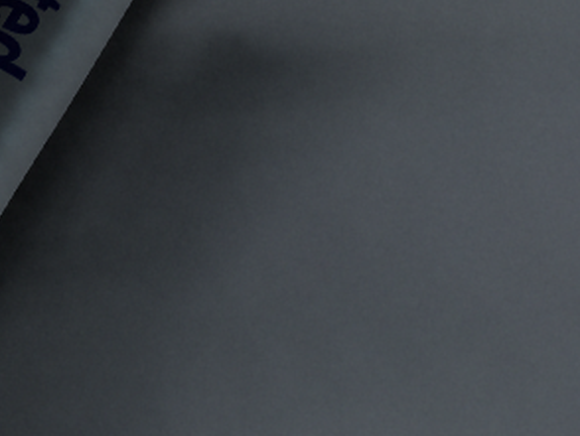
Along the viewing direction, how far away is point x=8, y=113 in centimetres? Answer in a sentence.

I'd say 24 cm.

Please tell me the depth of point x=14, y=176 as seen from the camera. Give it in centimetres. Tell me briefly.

Maybe 24 cm.

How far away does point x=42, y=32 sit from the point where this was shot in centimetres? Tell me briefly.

Roughly 24 cm from the viewpoint.

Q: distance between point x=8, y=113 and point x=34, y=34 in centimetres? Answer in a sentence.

I'd say 2 cm.

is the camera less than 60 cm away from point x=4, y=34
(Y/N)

Y

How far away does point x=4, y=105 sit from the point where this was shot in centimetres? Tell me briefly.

Depth: 24 cm.

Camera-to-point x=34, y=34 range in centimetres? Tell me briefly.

24 cm from the camera.

